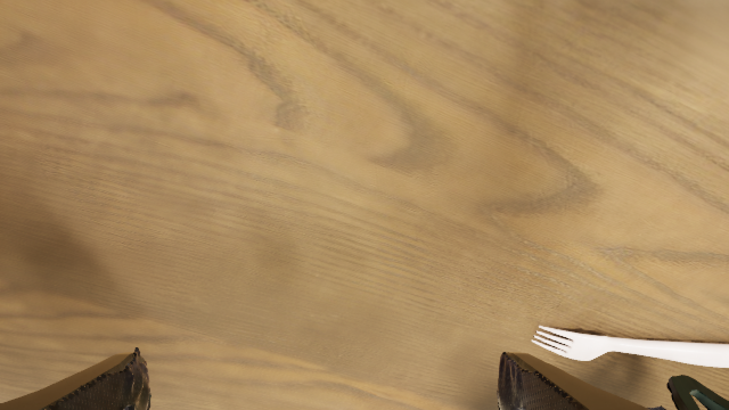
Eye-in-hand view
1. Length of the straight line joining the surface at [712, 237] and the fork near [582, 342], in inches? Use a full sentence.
The actual distance between the surface at [712, 237] and the fork near [582, 342] is close to 4.2 in.
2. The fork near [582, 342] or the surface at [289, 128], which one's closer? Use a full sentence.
For the surface at [289, 128] versus the fork near [582, 342], closer to the camera is the surface at [289, 128].
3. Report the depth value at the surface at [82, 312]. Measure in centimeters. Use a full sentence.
In camera coordinates, the surface at [82, 312] has a depth of 38.8 cm.
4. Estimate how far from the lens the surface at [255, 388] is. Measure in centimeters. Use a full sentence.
Seen from the camera, the surface at [255, 388] lies at a depth of 44.4 cm.
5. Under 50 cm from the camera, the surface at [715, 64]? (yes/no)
Yes
